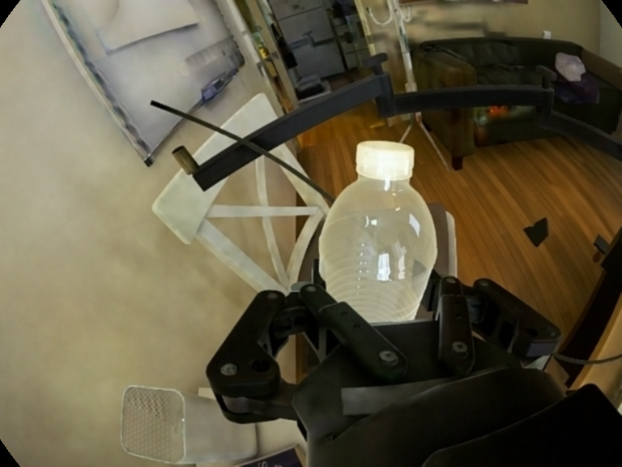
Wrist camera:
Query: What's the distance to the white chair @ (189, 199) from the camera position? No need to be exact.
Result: Looks like 0.42 metres.
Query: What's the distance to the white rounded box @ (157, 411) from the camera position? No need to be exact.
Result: Looks like 0.23 metres.
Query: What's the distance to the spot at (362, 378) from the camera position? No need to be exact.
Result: Looks like 0.07 metres.
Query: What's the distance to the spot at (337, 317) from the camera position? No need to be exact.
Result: Looks like 0.09 metres.
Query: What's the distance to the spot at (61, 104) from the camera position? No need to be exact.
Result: Looks like 0.27 metres.
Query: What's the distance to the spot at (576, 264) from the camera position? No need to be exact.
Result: Looks like 0.77 metres.
